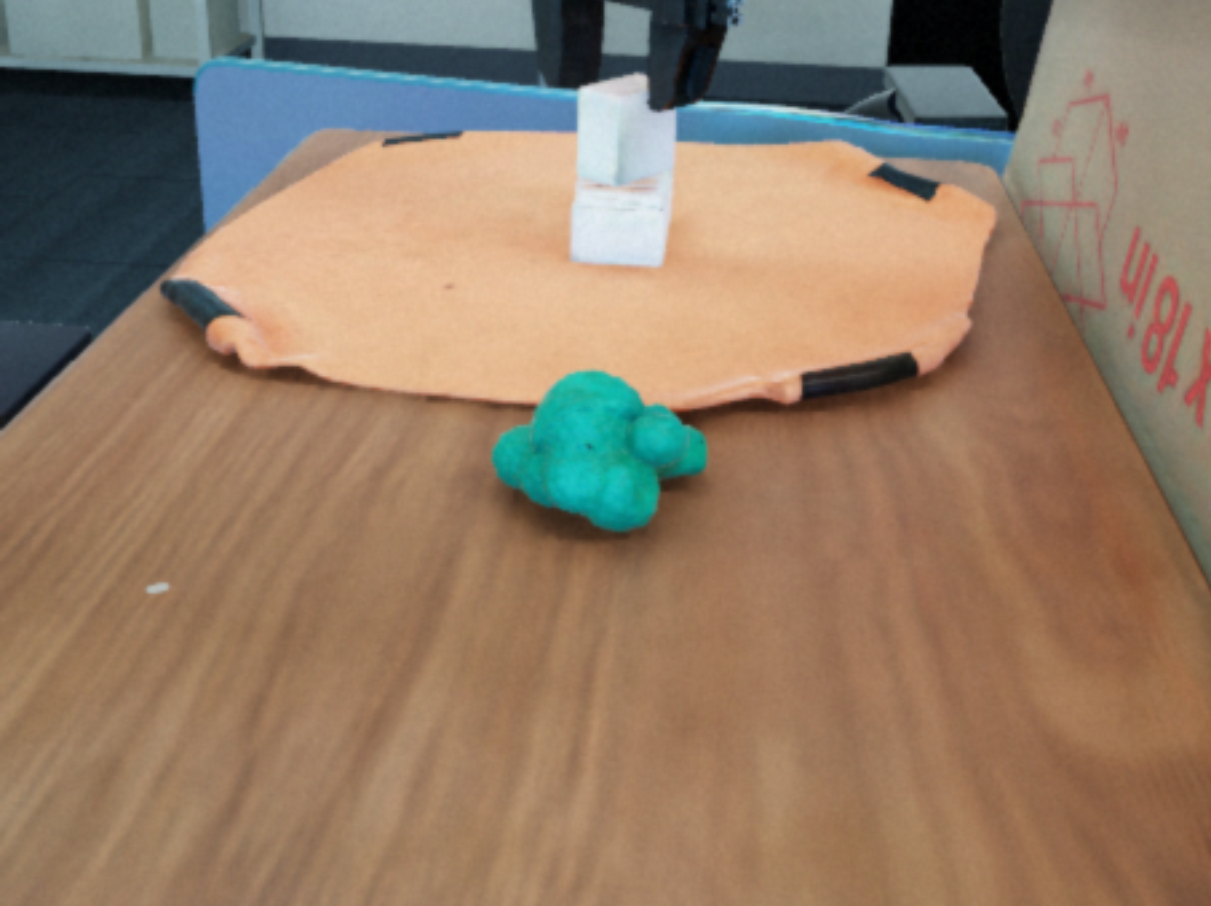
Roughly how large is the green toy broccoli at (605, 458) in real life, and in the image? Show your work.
Real size ≈ 4.0 cm
Edge pixels: (535, 411), (659, 494)
Apparent size = √((659 − 535)² + (494 − 411)²) = 149 px
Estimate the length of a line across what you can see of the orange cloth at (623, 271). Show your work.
Real size ≈ 29.6 cm
Edge pixels: (187, 256), (975, 284)
Apparent size = √((975 − 187)² + (284 − 256)²) = 788 px
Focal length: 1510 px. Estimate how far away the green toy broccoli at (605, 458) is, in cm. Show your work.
Distance from the camera = focal length × real size ÷ apparent size = 1510 × 4.0 ÷ 149 = 40.5 cm
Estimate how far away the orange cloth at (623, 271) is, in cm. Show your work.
Distance from the camera = focal length × real size ÷ apparent size = 1510 × 29.6 ÷ 788 = 56.7 cm
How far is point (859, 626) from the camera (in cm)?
36.3
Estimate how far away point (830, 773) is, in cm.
31.3
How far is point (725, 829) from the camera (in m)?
0.296
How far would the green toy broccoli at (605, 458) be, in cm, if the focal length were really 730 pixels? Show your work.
Distance from the camera = focal length × real size ÷ apparent size = 730 × 4.0 ÷ 149 = 19.6 cm
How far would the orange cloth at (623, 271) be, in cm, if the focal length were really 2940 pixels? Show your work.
Distance from the camera = focal length × real size ÷ apparent size = 2940 × 29.6 ÷ 788 = 110.4 cm
